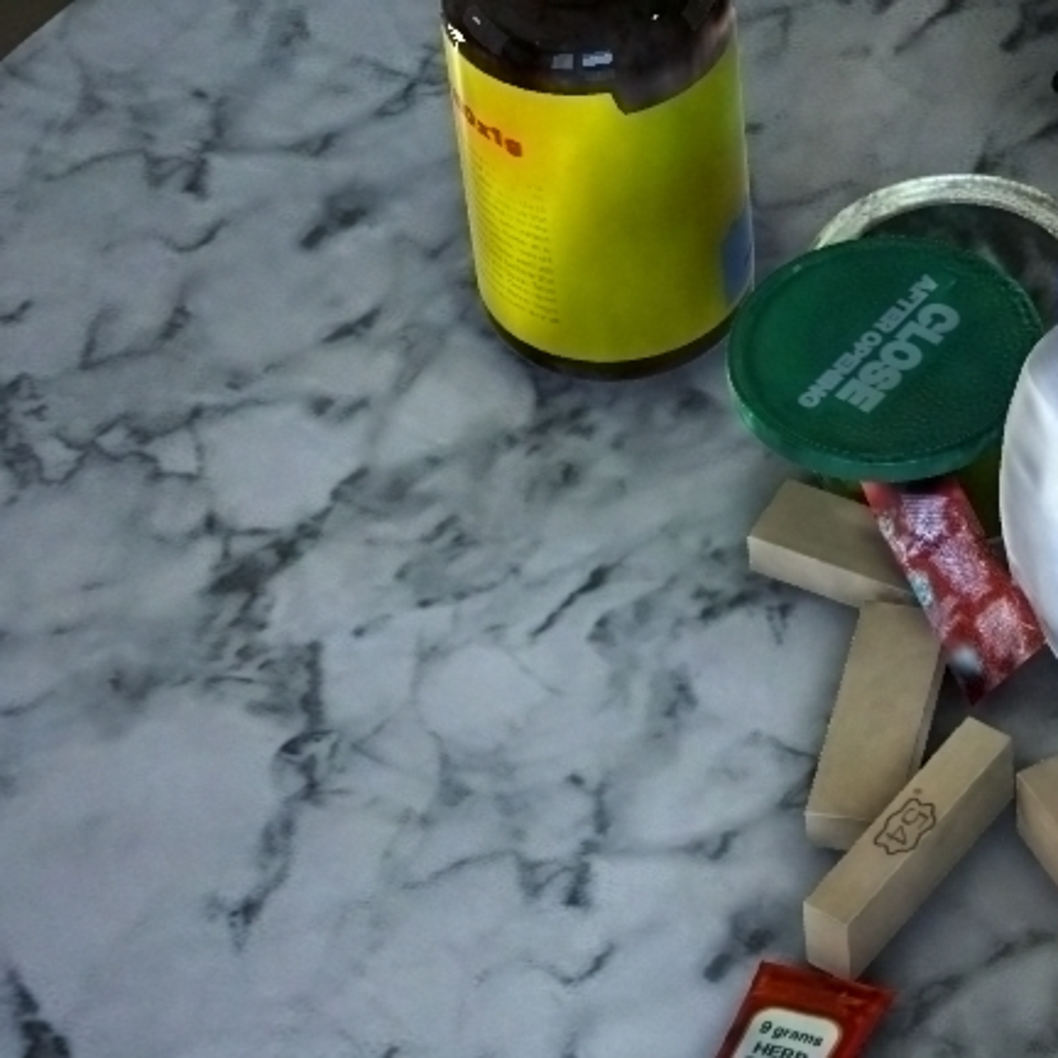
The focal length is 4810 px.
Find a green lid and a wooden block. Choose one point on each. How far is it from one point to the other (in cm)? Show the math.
Green lid: at (838, 368), depth ≈ 129.3 cm
Wooden block: at (882, 667), depth ≈ 129.1 cm
Offset in the image plane ≈ 8.1 cm
Depth offset = 129.3 - 129.1 = 0.2 cm
Total distance = sqrt(offset in the image plane^2 + depth offset^2) = sqrt(8.1^2 + 0.2^2) = 8.1 cm
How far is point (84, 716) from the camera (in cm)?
130.6
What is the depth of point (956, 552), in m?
1.296
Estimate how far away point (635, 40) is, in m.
1.293
